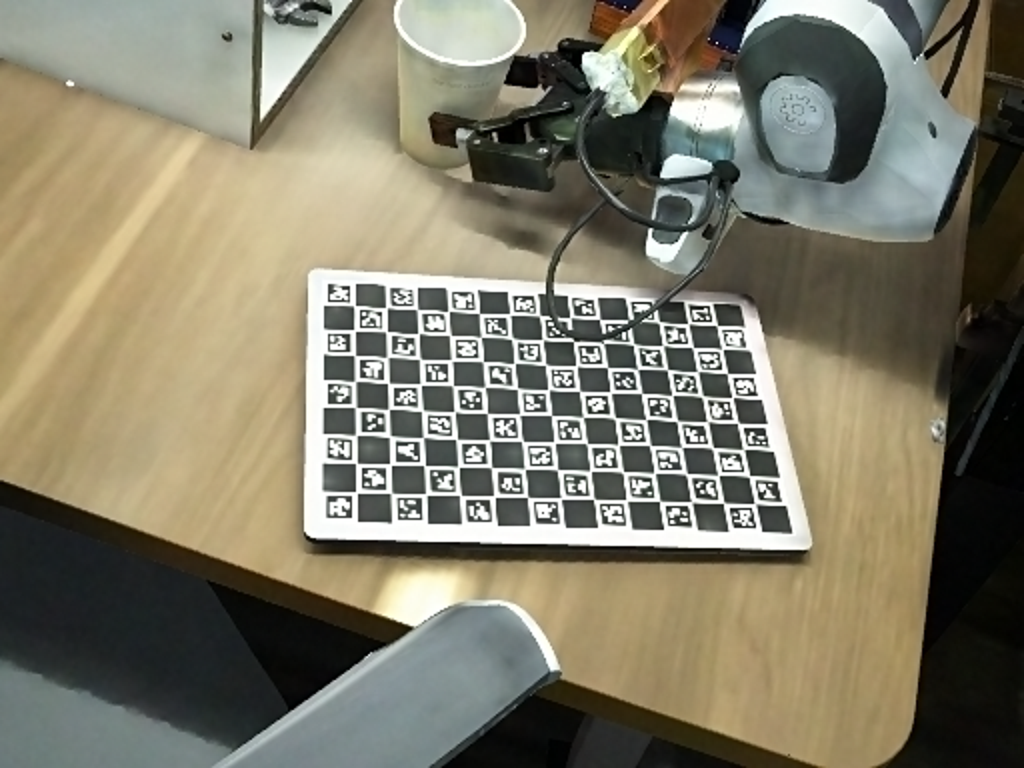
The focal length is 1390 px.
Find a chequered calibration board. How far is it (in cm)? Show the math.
Location: (503, 453)
Edge pixels: (306, 405), (783, 425)
Span in pixels = sqrt((783 - 306)^2 + (425 - 405)^2) = 477 px
Real span: about 29.8 cm
Distance = focal length * real span / span in pixels = 1390 * 29.8 / 477 = 86.8 cm
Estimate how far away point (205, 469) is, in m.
0.811
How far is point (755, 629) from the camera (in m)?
0.803
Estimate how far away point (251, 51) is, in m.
0.912
